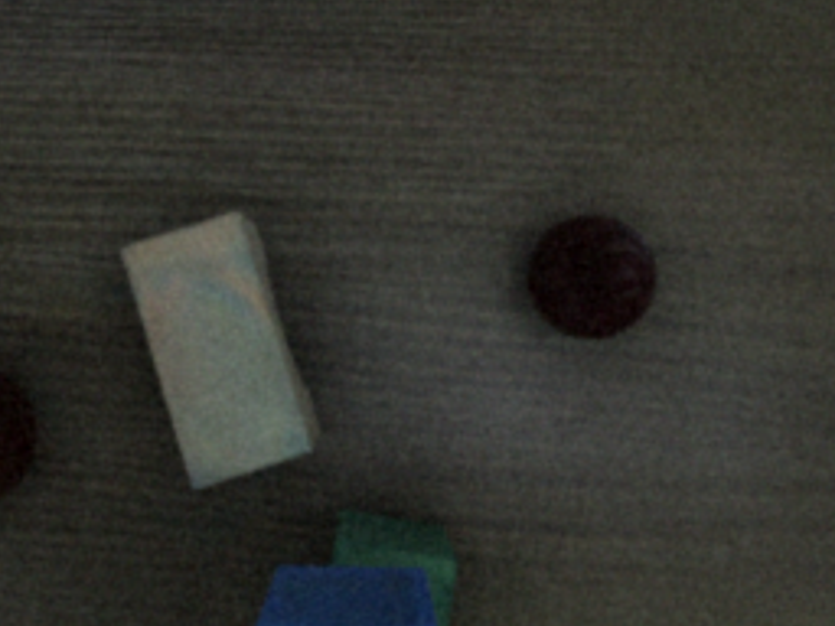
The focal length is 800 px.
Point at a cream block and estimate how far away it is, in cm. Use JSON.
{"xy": [213, 301], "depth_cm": 18.7}
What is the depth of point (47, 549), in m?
0.212
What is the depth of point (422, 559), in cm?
18.4
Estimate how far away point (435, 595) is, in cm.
18.3
